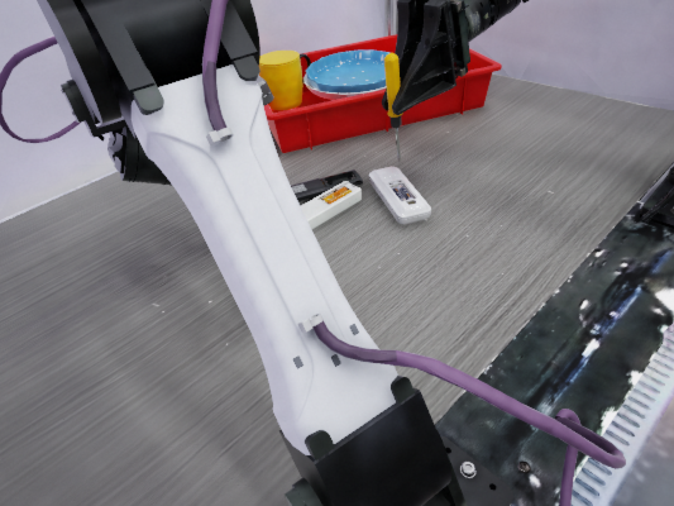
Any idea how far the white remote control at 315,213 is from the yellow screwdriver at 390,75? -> 203 mm.
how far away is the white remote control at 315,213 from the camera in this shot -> 635 mm.
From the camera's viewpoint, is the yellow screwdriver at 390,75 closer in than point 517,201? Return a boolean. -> True
